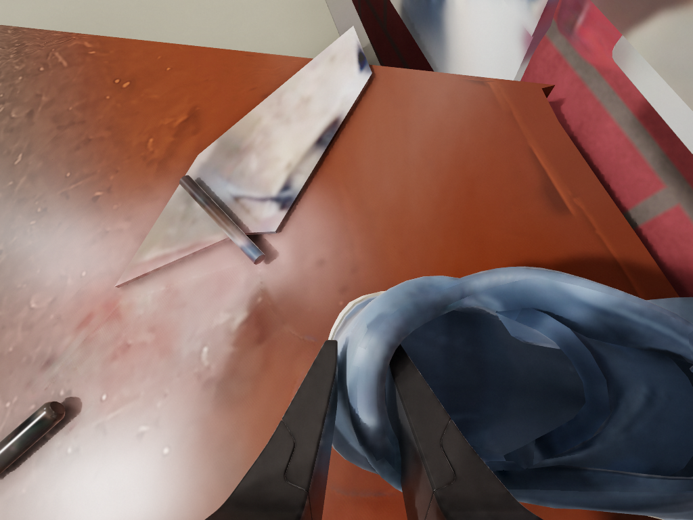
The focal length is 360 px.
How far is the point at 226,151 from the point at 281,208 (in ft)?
0.227

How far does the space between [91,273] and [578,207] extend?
0.354m

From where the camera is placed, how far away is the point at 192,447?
0.733 feet

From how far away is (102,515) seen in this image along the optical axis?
215 millimetres

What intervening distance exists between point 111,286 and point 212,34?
272 mm

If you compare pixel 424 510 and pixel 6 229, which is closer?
pixel 424 510

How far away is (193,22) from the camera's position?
0.376m

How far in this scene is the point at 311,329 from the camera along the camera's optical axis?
24.2cm

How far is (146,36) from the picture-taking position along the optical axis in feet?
1.232

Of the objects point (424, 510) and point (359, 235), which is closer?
point (424, 510)

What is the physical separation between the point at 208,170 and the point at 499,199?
0.722 feet

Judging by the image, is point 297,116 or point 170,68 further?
point 170,68

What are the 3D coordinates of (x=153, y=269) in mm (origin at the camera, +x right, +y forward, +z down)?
(-137, 257, 6)

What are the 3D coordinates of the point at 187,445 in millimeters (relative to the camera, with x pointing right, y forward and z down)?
(-99, 224, 115)

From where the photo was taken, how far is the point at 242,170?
27.8cm

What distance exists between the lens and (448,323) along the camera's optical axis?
182mm

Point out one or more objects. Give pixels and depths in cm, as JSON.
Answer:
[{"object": "black marker pen", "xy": [36, 422], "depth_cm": 21.9}]

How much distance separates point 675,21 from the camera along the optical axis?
83mm
